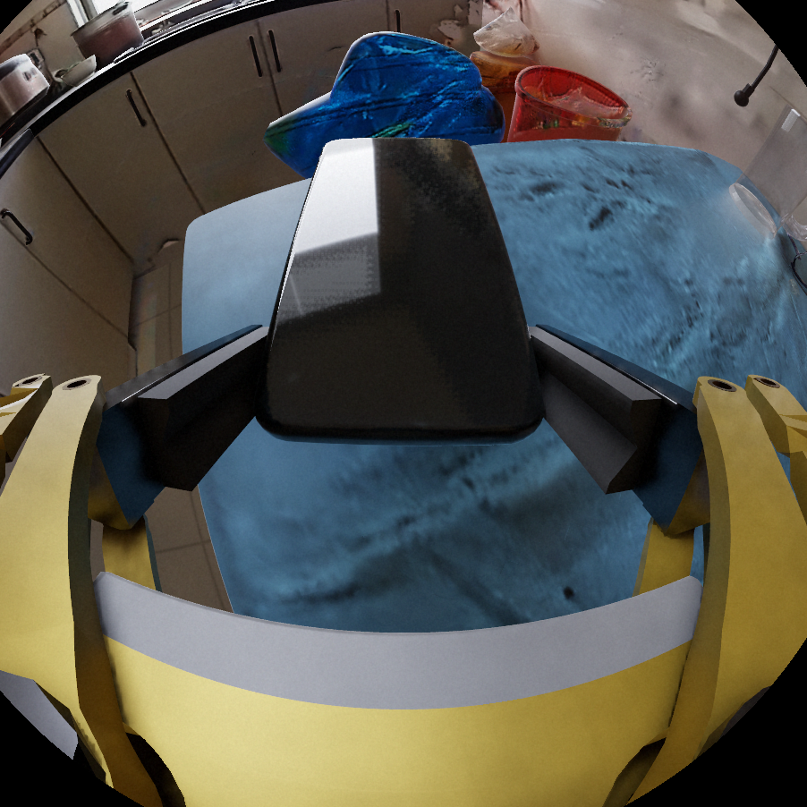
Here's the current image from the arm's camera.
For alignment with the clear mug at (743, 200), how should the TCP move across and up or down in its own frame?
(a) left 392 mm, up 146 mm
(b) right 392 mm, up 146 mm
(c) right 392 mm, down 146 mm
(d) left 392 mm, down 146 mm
b
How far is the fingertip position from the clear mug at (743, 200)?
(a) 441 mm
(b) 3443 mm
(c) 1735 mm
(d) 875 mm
a
